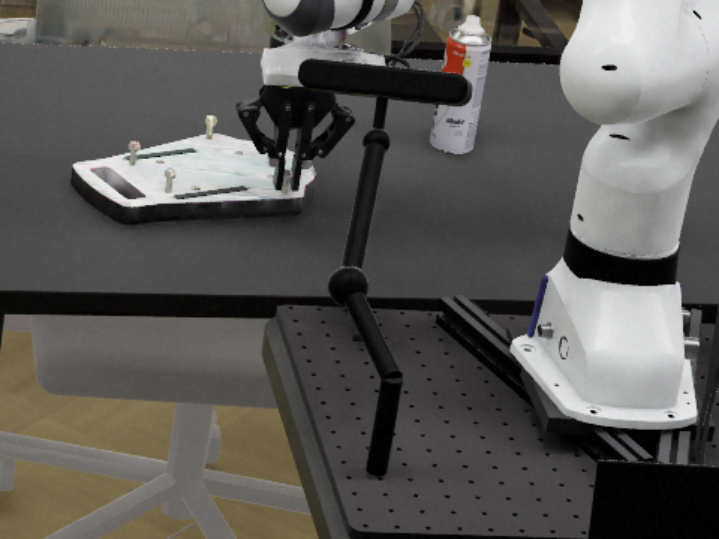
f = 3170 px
**From the camera, how far is the spot at (502, 419)? Measure in metres.**
approx. 3.16m

**Between the spot at (171, 187) and the spot at (526, 431), what's the distance? Measure in metres.**
approx. 0.57m

**How much farther from the viewer is the spot at (475, 32) than the spot at (526, 431)? Measure in metres.**
approx. 0.58m

**please estimate depth for the white plate at (168, 181)
Measure in metres.**
approx. 3.49m

